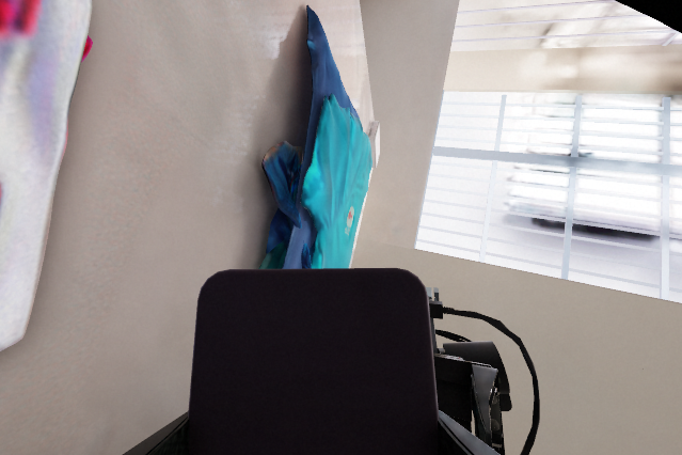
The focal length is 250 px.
Operator: Approach-axis distance from fingertips to the turquoise shirt at (348, 142), please. Tell me briefly.
Robot: Approx. 273 mm.
Operator: State whether the turquoise shirt at (348, 142) appears left or right of the gripper. Tell me briefly.
Robot: Right, no doubt.
Operator: Does pointing the jaws straight at the turquoise shirt at (348, 142) require an upward or a downward shift in the gripper camera image? Tell me briefly.
Robot: It has to go up to point at the turquoise shirt at (348, 142).
